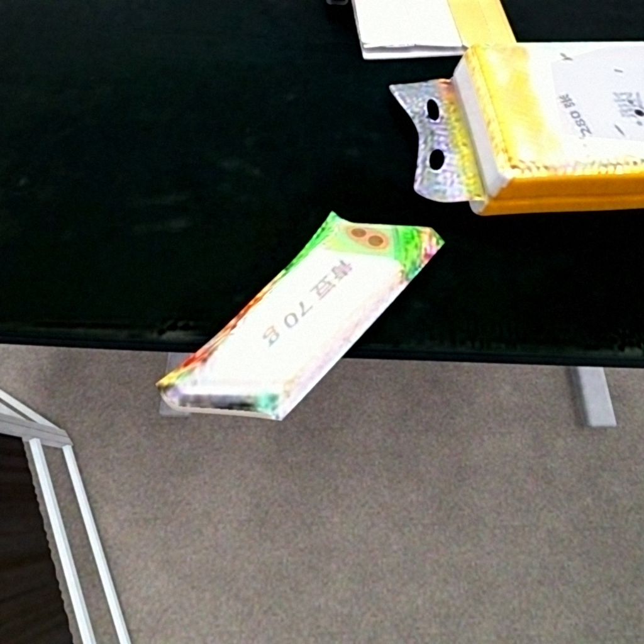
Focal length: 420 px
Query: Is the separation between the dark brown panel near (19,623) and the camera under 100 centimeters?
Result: yes
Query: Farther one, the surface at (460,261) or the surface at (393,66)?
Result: surface at (393,66)
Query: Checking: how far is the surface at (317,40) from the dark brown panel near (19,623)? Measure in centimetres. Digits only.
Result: 82.6
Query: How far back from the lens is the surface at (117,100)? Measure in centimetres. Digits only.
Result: 38.0
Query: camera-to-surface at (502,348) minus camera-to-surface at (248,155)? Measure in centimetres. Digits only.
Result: -5.7
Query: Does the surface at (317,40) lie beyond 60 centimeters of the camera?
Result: no
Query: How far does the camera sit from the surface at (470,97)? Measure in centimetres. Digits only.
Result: 33.2
